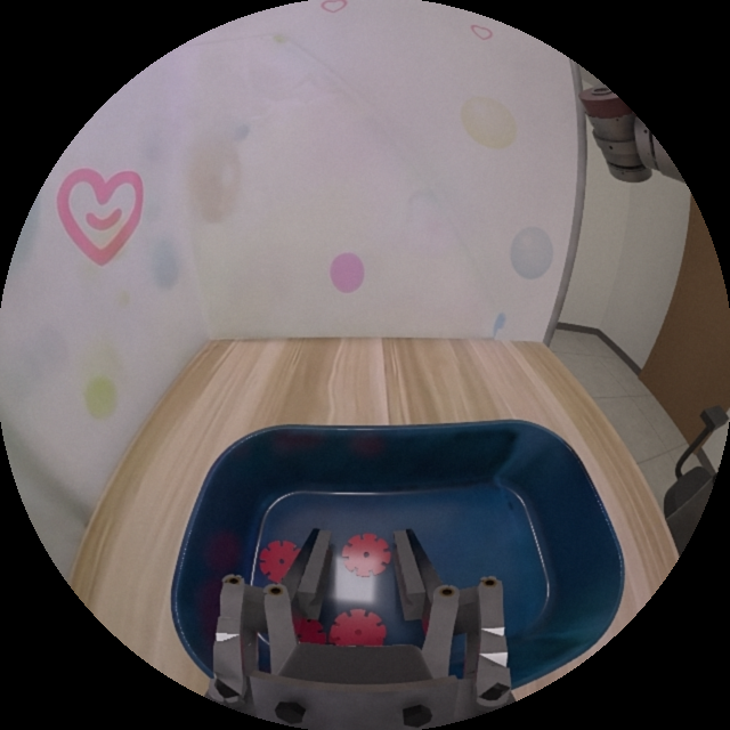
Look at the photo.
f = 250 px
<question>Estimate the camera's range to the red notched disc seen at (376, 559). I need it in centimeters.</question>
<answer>13.4 centimetres</answer>
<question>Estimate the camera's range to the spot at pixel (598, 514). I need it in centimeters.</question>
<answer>8.8 centimetres</answer>
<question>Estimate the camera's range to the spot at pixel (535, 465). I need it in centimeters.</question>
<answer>15.4 centimetres</answer>
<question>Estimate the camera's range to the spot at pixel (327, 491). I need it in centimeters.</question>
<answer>18.0 centimetres</answer>
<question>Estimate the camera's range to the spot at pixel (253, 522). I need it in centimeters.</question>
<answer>14.9 centimetres</answer>
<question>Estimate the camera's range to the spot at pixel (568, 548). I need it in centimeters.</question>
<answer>10.0 centimetres</answer>
